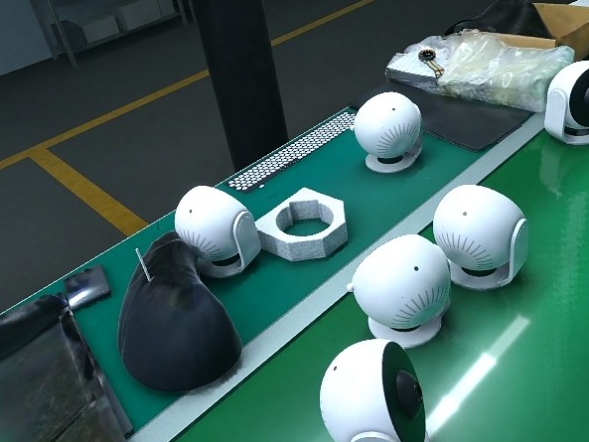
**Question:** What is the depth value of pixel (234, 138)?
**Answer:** 140.7 centimetres.

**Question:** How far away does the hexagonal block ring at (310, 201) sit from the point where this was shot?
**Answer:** 88.4 centimetres.

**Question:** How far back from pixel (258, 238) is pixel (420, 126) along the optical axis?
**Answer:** 14.8 centimetres.

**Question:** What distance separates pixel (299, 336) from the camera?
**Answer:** 70.7 centimetres.

